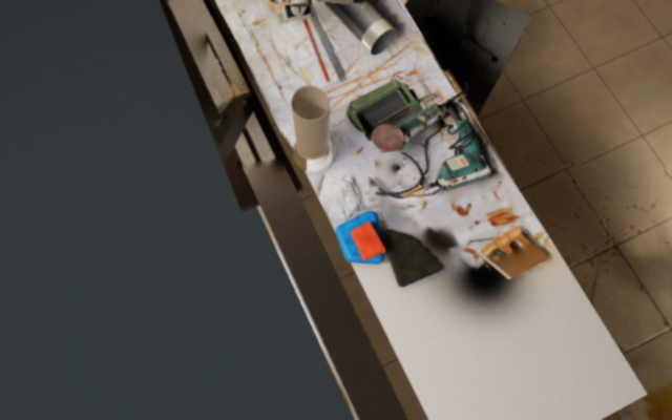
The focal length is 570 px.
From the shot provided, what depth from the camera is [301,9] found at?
5.290 ft

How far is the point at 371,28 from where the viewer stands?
179.9 centimetres

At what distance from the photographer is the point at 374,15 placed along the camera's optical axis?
1.812m

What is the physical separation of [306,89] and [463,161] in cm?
52.3

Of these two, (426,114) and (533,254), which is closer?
(533,254)

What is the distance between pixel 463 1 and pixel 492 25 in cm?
35.9

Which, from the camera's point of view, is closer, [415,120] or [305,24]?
[415,120]

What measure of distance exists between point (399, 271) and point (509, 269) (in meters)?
0.314

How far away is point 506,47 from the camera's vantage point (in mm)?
2407

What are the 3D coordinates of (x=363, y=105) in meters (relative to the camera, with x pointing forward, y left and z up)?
(1.811, -0.089, 0.333)

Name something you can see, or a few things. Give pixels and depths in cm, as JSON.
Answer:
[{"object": "gray pipe", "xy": [360, 19], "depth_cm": 181.2}, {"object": "dark flat slab", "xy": [417, 259], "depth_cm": 165.2}, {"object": "teal power drill", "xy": [455, 170], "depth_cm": 168.8}, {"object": "steel ruler", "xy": [316, 20], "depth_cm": 193.0}, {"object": "green angle grinder", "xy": [382, 135], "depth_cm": 167.9}]

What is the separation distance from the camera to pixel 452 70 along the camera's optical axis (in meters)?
2.374

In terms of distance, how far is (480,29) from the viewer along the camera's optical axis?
2.424 m

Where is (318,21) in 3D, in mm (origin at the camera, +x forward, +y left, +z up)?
(1929, 59, 639)

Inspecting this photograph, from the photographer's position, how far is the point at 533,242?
5.423 feet

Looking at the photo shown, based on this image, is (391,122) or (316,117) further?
(391,122)

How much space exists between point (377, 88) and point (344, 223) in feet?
1.545

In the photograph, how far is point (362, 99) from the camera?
1.818 metres
